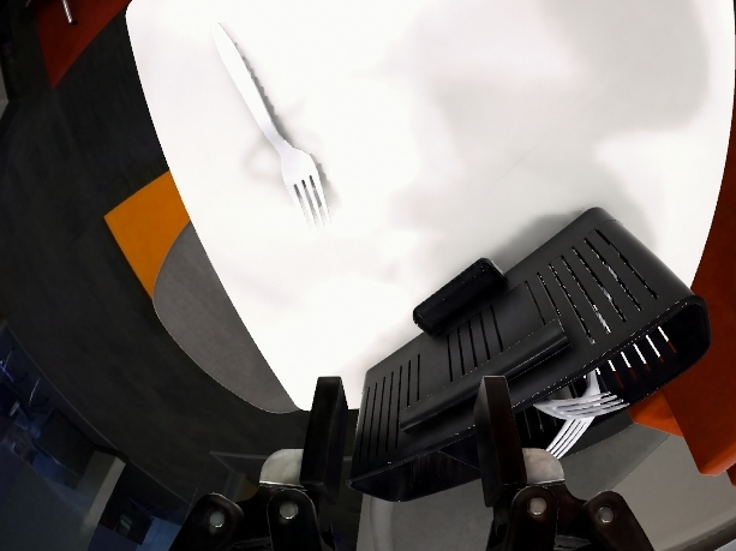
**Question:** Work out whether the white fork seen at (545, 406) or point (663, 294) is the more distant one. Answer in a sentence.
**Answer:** Between the white fork seen at (545, 406) and point (663, 294), the object deeper in the scene is the white fork seen at (545, 406).

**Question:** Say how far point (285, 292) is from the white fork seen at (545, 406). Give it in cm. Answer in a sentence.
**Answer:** The white fork seen at (545, 406) lies at a distance from point (285, 292) of about 20.9 cm.

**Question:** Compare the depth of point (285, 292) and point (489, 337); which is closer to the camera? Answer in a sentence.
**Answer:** Measured from the camera, the closer of point (285, 292) and point (489, 337) is point (489, 337).

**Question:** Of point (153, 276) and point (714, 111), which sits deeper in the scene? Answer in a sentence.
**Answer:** Of point (153, 276) and point (714, 111), the one with the larger depth is point (153, 276).

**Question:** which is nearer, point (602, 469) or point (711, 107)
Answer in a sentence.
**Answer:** Comparing point (602, 469) with point (711, 107), the nearer to the camera is point (711, 107).

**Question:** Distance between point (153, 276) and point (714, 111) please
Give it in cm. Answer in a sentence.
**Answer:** The actual distance between point (153, 276) and point (714, 111) is close to 156.1 cm.

